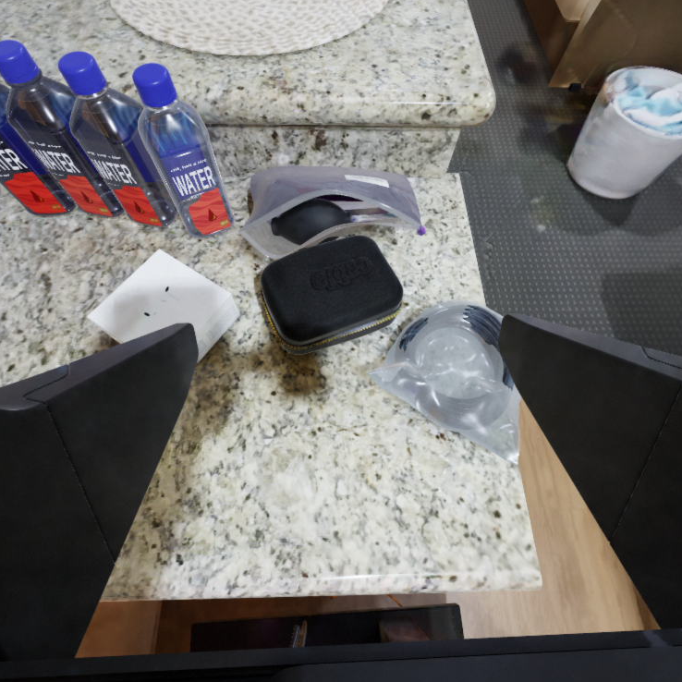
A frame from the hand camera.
The white bin at pixel column 639, row 140 farther than the black case at pixel column 311, row 308 by? In cm, please. Round it. Digits only. 104
From this vantage point, how far off is the clear plastic bag at pixel column 453, row 383? In cm, please. Round it. Digits only. 37
The blue capped water bottle at pixel column 199, row 211 is how far from the camera? In cm, please. Round it. Digits only. 42
distance from camera to the spot at column 605, row 602? In cm, please. Round it. Digits only. 106
Estimate depth: the spot at column 221, row 332. In cm, please. Round it. Digits only. 41
